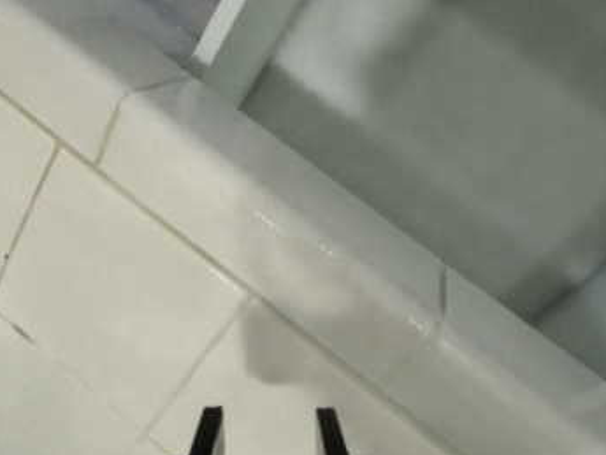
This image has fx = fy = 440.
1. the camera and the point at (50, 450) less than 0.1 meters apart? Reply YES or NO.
NO
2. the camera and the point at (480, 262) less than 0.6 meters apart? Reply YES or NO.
YES
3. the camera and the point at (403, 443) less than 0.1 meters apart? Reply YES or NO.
NO
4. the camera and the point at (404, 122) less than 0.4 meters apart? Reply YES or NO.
YES
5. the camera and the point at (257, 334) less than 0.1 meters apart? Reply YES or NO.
NO
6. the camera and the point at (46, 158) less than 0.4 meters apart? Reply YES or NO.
YES
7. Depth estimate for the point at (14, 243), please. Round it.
0.21 meters
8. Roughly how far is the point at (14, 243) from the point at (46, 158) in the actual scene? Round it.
0.05 meters
